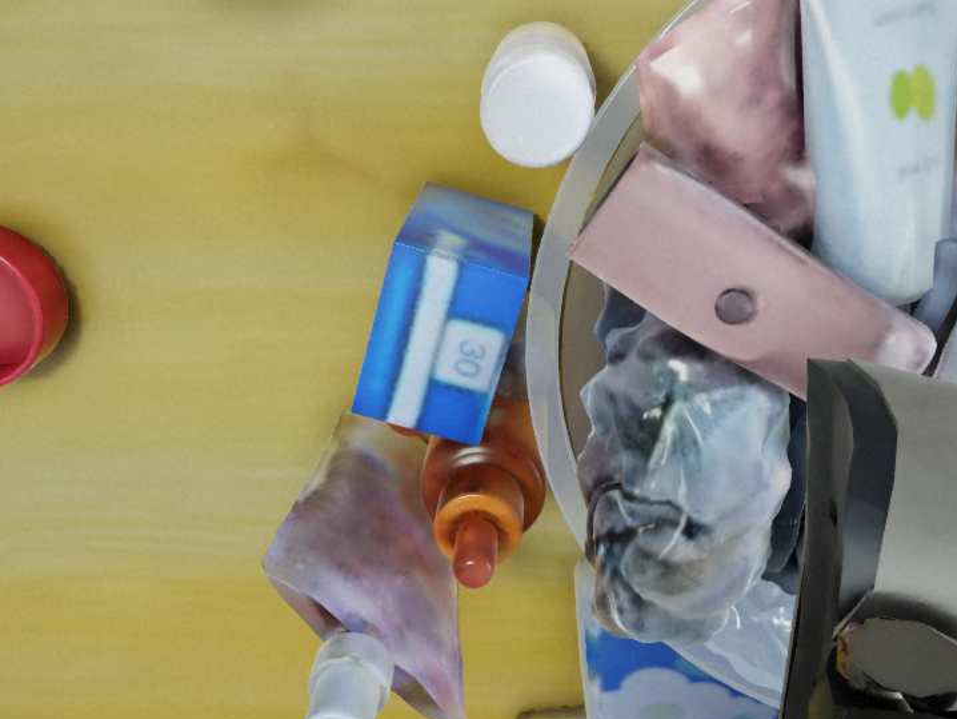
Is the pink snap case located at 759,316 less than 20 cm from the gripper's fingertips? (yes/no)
yes
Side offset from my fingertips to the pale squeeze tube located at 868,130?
9.9 cm to the right, approximately.
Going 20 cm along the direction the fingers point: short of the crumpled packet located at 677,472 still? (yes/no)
no
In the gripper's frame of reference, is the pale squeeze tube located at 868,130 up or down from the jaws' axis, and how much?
A correction of 2.2 cm up.
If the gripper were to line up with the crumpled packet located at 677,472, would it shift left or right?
For the crumpled packet located at 677,472, it's right.
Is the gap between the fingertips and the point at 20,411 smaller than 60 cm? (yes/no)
yes
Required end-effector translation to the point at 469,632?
Head 0.1 cm to the right, 18.3 cm down and 21.7 cm forward.
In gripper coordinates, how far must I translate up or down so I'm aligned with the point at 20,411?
In the gripper frame, the vertical correction needed to align with the point at 20,411 is 9.4 cm down.
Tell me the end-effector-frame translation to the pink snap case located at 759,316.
In the gripper frame, the offset from the fingertips to the pink snap case located at 759,316 is 7.4 cm to the right, 2.0 cm down and 11.8 cm forward.
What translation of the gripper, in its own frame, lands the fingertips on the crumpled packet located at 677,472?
The TCP reaches the crumpled packet located at 677,472 after a tool-frame translation of 5.7 cm to the right, 5.9 cm down and 11.5 cm forward.
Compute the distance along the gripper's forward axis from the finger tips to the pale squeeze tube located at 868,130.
13.1 cm.
